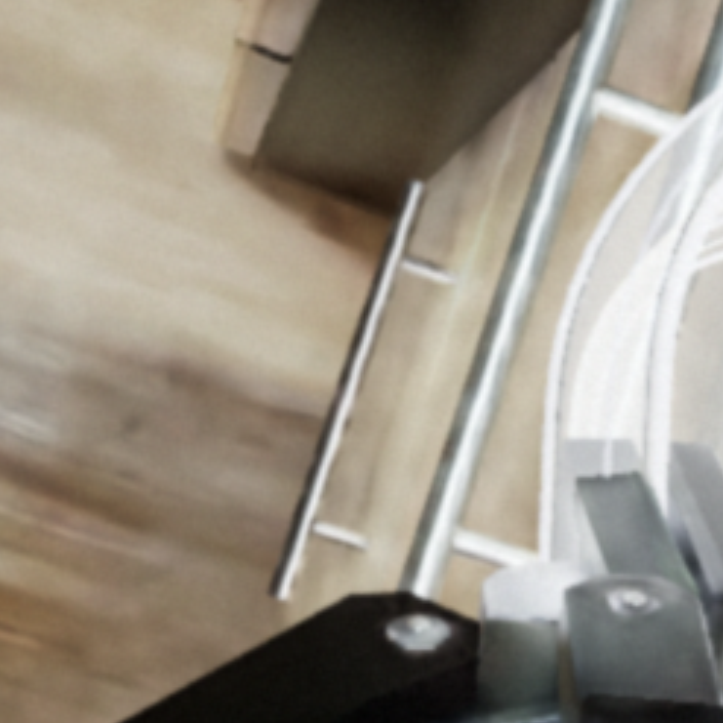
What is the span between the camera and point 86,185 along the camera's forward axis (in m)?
1.069

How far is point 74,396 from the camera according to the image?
105.4cm

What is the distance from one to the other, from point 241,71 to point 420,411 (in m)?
0.253

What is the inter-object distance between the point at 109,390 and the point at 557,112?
66.4 centimetres

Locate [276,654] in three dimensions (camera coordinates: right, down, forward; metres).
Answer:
(-0.006, 0.022, 0.117)

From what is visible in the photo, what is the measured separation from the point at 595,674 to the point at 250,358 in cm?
96.5

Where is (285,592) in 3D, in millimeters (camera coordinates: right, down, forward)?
(-35, 106, 707)

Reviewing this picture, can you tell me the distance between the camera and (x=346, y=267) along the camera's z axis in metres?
1.091

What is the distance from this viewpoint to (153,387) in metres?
1.063

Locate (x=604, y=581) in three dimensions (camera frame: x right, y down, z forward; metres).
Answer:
(0.020, 0.018, 0.130)

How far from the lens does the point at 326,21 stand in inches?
29.32

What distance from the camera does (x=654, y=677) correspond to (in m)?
0.115

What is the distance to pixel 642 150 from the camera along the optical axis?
0.487 metres

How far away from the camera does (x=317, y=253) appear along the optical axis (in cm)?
108.9

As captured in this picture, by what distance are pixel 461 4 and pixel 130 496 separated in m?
0.497

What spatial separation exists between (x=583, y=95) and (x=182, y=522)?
0.672 meters

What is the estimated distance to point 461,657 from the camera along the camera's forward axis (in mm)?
118
